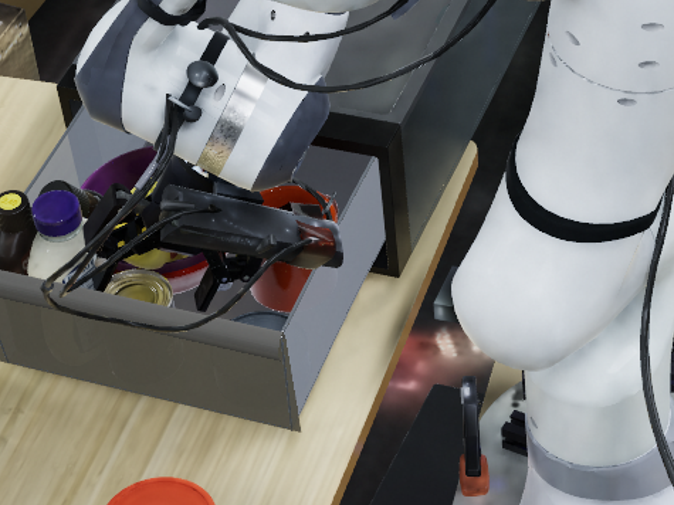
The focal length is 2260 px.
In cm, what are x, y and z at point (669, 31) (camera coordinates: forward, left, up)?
(140.2, -20.6, 13.7)

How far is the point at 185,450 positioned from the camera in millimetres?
1923

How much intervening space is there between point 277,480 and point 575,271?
0.46m

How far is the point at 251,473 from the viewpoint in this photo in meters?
1.90

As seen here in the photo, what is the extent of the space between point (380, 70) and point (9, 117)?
1.448ft

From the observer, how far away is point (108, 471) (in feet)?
6.27

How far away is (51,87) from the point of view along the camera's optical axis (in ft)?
7.59

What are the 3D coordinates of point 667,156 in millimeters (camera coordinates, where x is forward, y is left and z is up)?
(1493, -218, 63)

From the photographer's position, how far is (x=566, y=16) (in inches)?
56.24

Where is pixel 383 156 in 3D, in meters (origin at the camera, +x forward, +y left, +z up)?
(1.957, -0.040, 0.083)

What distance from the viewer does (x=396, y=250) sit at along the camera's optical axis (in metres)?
2.03

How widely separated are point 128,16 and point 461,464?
0.55m

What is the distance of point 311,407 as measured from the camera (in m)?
1.95

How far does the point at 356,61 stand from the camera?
2052mm

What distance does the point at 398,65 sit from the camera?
204.2cm
